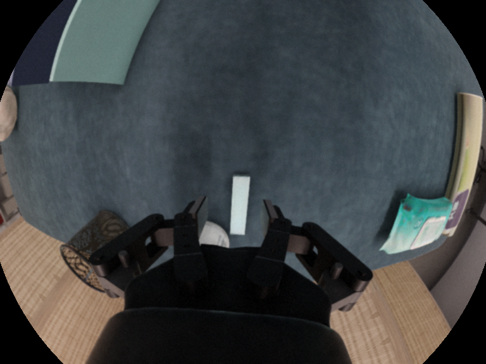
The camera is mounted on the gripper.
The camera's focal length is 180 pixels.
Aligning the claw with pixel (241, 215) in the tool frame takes 0.6 centimetres to the right and 3.0 centimetres down.
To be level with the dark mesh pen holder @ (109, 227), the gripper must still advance 6.1 centimetres.
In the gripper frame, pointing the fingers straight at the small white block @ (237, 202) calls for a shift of 0.2 centimetres to the right and 1.2 centimetres down.
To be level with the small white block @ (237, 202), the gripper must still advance 4.5 centimetres.
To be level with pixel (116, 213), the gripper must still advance 5.8 centimetres.
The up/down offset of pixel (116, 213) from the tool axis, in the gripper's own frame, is 4.2 centimetres down.
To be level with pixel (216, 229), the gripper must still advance 4.1 centimetres.
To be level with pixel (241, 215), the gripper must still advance 4.8 centimetres.
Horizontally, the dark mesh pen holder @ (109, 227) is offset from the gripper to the left.
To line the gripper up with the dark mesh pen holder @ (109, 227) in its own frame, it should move 21.4 centimetres to the left and 7.2 centimetres down.
